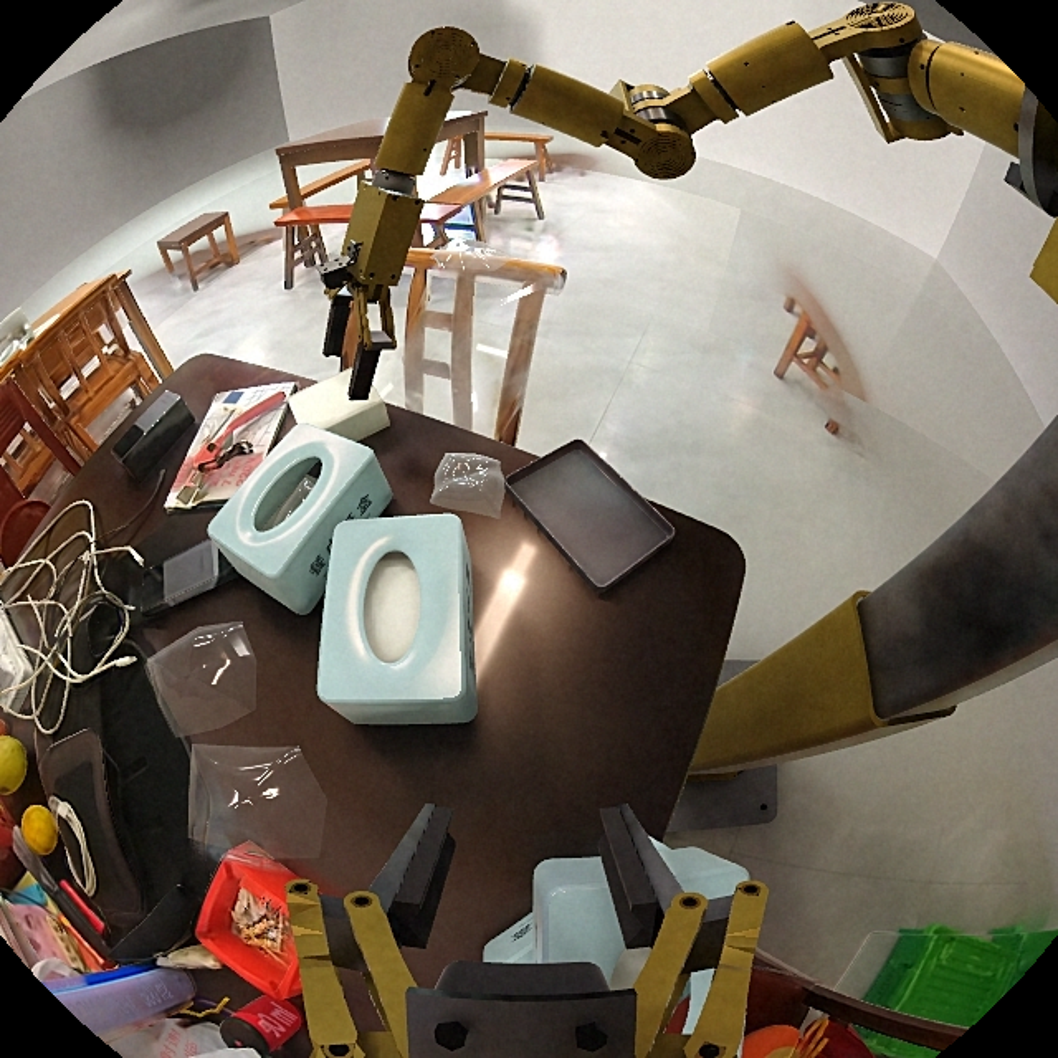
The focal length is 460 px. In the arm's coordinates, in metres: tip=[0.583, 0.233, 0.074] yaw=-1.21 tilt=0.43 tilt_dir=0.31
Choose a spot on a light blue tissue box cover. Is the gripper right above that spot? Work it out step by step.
Light blue tissue box cover: at (362, 696)
Where the gripper would land: (522, 807)
Gap right in the image: about -0.110 m
Gap up in the image: about 0.073 m
Image right, in the arm's axes = (cos(yaw), sin(yaw)) = (cos(-1.21), sin(-1.21)) = (0.353, -0.936)
Image up, in the arm's axes = (-sin(yaw), cos(yaw)) = (0.936, 0.353)
Move = gap right * image right + gap up * image up = -0.110 * (0.353, -0.936) + 0.073 * (0.936, 0.353) = (0.029, 0.129) m
New position = tip + move = (0.583, 0.233) + (0.029, 0.129) = (0.612, 0.362) m
Distance to move = sqrt(0.029^2 + 0.129^2) = 0.132 m
Lined up (within 0.02 m)? 0.132 >= 0.02, so no
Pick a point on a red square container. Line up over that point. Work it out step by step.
Red square container: at (210, 936)
Where the gripper would land: (522, 807)
Gap right in the image: about -0.254 m
Gap up in the image: about -0.154 m
Image right, in the arm's axes = (cos(yaw), sin(yaw)) = (cos(-1.21), sin(-1.21)) = (0.353, -0.936)
Image up, in the arm's axes = (-sin(yaw), cos(yaw)) = (0.936, 0.353)
Move = gap right * image right + gap up * image up = -0.254 * (0.353, -0.936) + (-0.154) * (0.936, 0.353) = (-0.234, 0.183) m
New position = tip + move = (0.583, 0.233) + (-0.234, 0.183) = (0.349, 0.416) m
Distance to move = sqrt((-0.234)^2 + 0.183^2) = 0.297 m
Lined up already (within 0.02 m)? 0.297 >= 0.02, so no
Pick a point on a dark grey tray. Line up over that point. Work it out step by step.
Dark grey tray: at (571, 495)
Where the gripper would land: (522, 807)
Gap right in the image: about 0.049 m
Gap up in the image: about 0.299 m
Image right, in the arm's axes = (cos(yaw), sin(yaw)) = (cos(-1.21), sin(-1.21)) = (0.353, -0.936)
Image up, in the arm's axes = (-sin(yaw), cos(yaw)) = (0.936, 0.353)
Move = gap right * image right + gap up * image up = 0.049 * (0.353, -0.936) + 0.299 * (0.936, 0.353) = (0.297, 0.060) m
New position = tip + move = (0.583, 0.233) + (0.297, 0.060) = (0.880, 0.293) m
Distance to move = sqrt(0.297^2 + 0.060^2) = 0.303 m
Lined up already (within 0.02 m)? 0.303 >= 0.02, so no
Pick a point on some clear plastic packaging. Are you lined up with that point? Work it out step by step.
Clear plastic packaging: at (255, 817)
Where the gripper would land: (522, 807)
Gap right in the image: about -0.212 m
Gap up in the image: about -0.033 m
Image right, in the arm's axes = (cos(yaw), sin(yaw)) = (cos(-1.21), sin(-1.21)) = (0.353, -0.936)
Image up, in the arm's axes = (-sin(yaw), cos(yaw)) = (0.936, 0.353)
Move = gap right * image right + gap up * image up = -0.212 * (0.353, -0.936) + (-0.033) * (0.936, 0.353) = (-0.106, 0.187) m
New position = tip + move = (0.583, 0.233) + (-0.106, 0.187) = (0.477, 0.420) m
Distance to move = sqrt((-0.106)^2 + 0.187^2) = 0.215 m
Lined up (within 0.02 m)? 0.215 >= 0.02, so no
